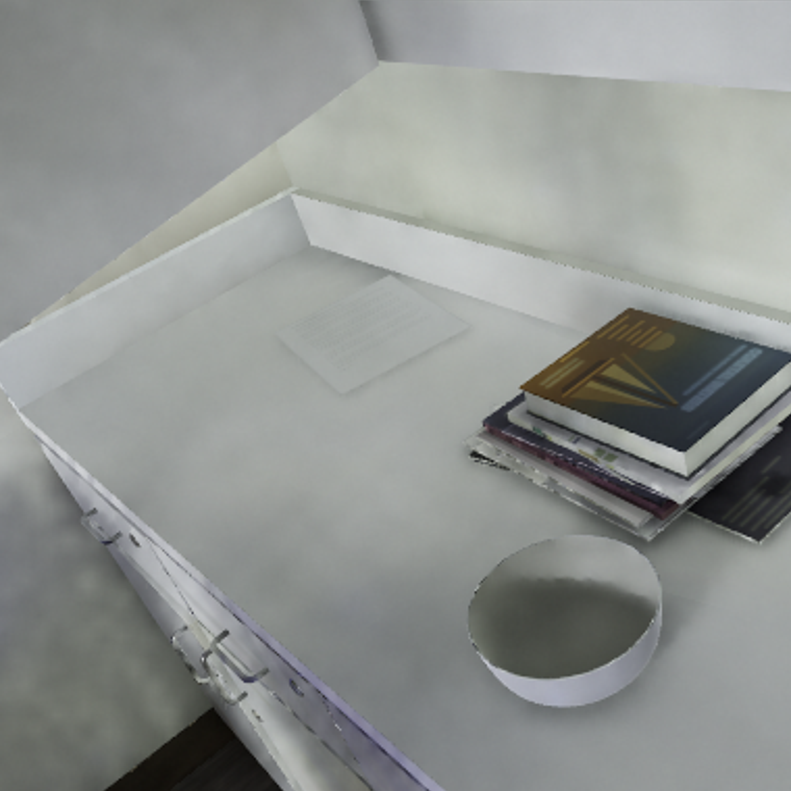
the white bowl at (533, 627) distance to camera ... 0.941 m
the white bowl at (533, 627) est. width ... 0.174 m
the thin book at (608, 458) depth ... 1.057 m
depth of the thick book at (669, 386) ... 1.074 m
